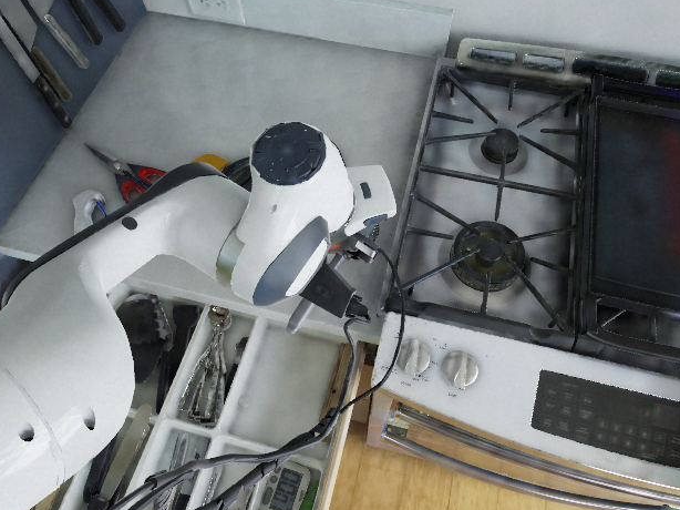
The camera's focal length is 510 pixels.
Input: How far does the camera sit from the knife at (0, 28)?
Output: It's 78.6 centimetres away.
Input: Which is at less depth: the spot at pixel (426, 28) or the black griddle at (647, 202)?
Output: The black griddle at (647, 202) is the nearer one.
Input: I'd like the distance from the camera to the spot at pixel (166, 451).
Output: Close to 85.4 centimetres.
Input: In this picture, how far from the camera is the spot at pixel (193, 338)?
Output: Estimated at 89.6 centimetres.
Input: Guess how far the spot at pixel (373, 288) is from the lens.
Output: 81.6 centimetres.
